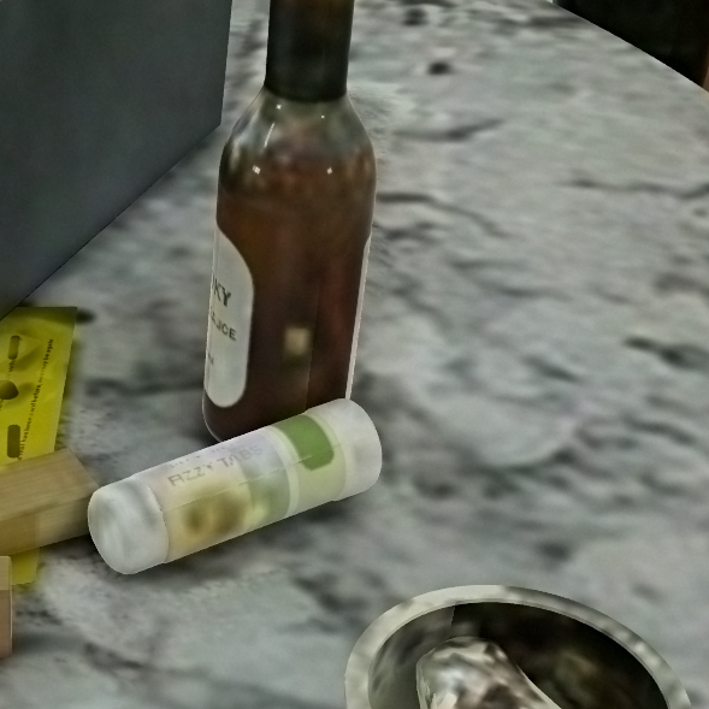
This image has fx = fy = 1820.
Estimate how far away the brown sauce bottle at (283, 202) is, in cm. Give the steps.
Actual size ~ 4.8 cm
Opposite edges: (216, 198), (374, 209)
Apparent size = sqrt((374 - 216)**2 + (209 - 198)**2) = 158 px
Distance from the camera = focal length * actual size / apparent size = 1820 * 4.8 / 158 = 55.3 cm
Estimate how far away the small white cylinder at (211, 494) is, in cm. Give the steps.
Actual size ~ 9.4 cm
Opposite edges: (92, 538), (377, 435)
Apparent size = sqrt((377 - 92)**2 + (538 - 435)**2) = 303 px
Distance from the camera = focal length * actual size / apparent size = 1820 * 9.4 / 303 = 56.5 cm
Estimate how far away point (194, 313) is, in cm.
66.1
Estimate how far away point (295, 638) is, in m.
0.522
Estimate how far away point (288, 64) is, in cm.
51.8
